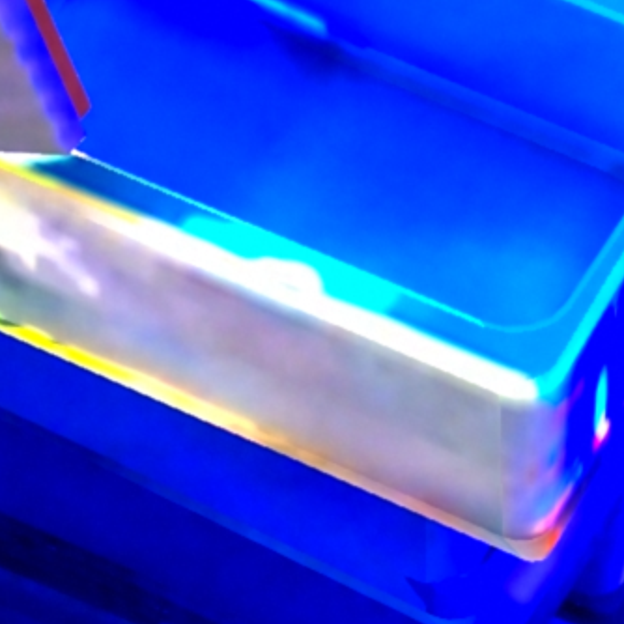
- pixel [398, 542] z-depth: 0.520 meters.
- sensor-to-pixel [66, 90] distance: 0.473 meters.
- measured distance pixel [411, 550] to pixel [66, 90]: 0.078 meters.
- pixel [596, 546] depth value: 0.561 meters.
